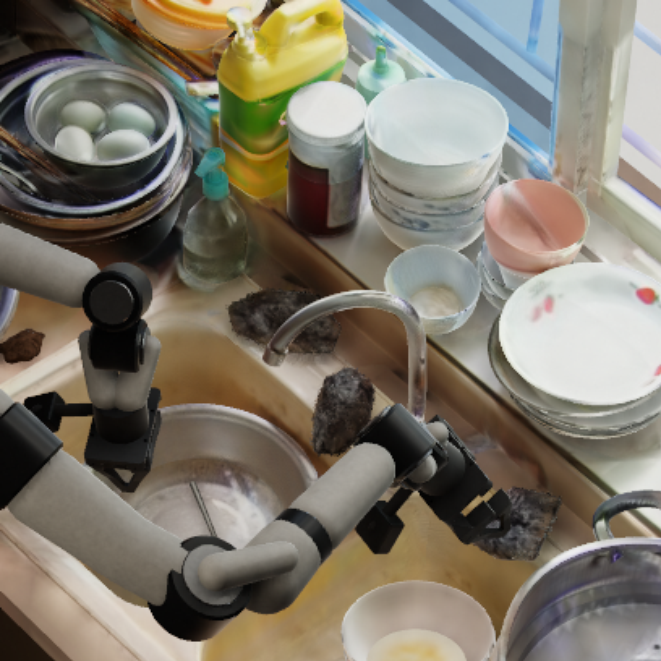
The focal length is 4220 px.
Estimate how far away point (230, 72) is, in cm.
463.2
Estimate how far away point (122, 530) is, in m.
4.003
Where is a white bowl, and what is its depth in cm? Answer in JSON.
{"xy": [425, 127], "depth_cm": 470.4}
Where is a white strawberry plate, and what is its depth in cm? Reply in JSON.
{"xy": [588, 345], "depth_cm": 455.3}
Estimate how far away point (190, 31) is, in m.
4.801
